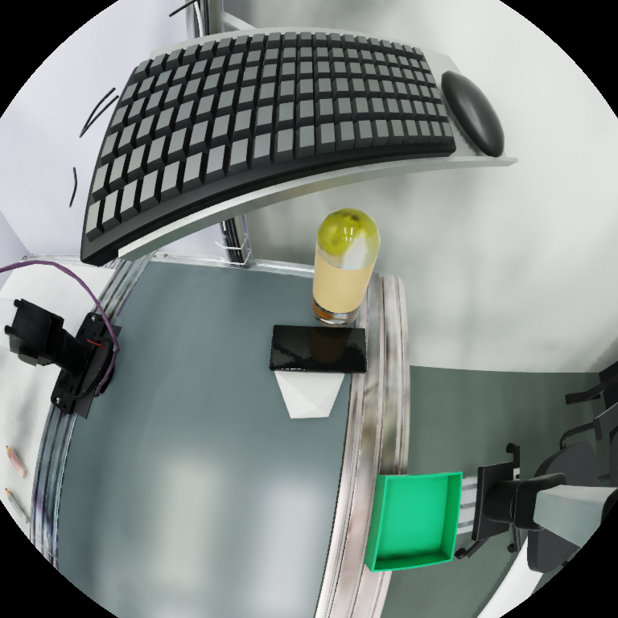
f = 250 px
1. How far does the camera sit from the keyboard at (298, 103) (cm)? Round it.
Approx. 10 centimeters
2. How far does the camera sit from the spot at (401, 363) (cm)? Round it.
Approx. 37 centimeters
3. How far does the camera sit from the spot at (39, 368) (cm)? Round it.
Approx. 30 centimeters
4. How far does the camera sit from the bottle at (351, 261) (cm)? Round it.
Approx. 26 centimeters
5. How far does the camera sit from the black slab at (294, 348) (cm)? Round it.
Approx. 35 centimeters
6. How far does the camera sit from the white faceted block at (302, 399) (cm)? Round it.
Approx. 31 centimeters
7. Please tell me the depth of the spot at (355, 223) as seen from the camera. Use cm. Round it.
Approx. 24 centimeters
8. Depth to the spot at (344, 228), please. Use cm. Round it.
Approx. 24 centimeters
